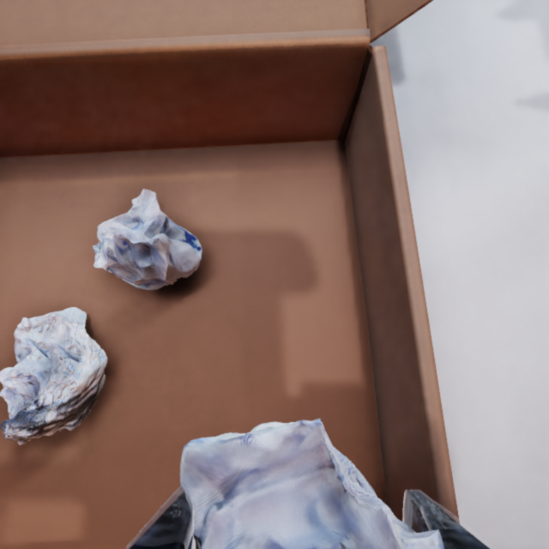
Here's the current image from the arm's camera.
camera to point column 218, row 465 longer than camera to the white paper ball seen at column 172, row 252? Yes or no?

no

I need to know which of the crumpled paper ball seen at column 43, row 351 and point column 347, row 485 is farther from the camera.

The crumpled paper ball seen at column 43, row 351 lies farther out.

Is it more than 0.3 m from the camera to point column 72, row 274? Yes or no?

no

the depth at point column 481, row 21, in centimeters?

Close to 24.1 cm.

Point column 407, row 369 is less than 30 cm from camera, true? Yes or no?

yes

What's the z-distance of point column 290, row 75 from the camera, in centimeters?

Roughly 17.6 cm from the viewpoint.

